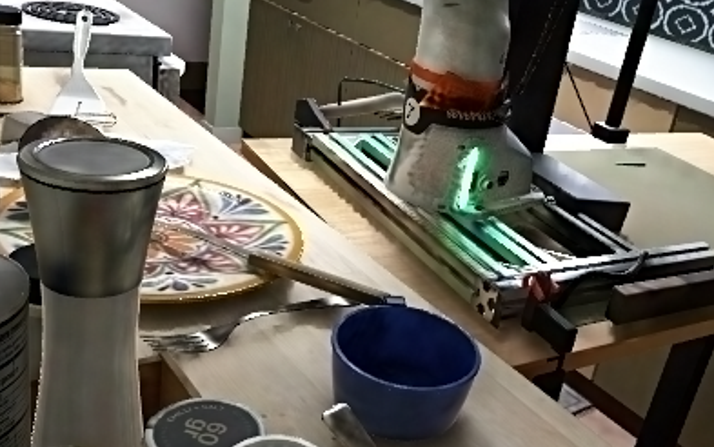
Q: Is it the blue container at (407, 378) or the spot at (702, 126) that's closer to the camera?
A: The blue container at (407, 378).
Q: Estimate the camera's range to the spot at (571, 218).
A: Approximately 100.9 cm.
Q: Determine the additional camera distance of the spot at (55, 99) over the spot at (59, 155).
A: Approximately 70.7 cm.
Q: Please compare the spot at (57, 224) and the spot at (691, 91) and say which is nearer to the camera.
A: The spot at (57, 224).
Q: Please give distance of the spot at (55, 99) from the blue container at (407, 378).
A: Approximately 70.8 cm.
